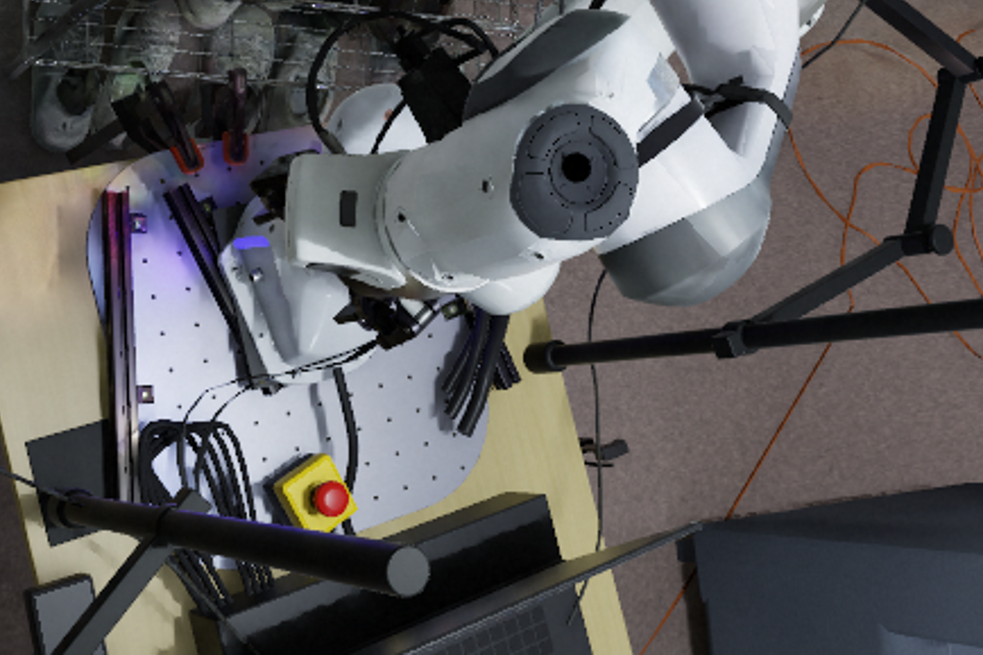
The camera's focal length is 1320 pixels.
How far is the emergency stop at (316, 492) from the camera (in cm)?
143.0
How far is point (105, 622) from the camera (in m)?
1.001
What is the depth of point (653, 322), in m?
2.713
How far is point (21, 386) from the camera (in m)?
1.353
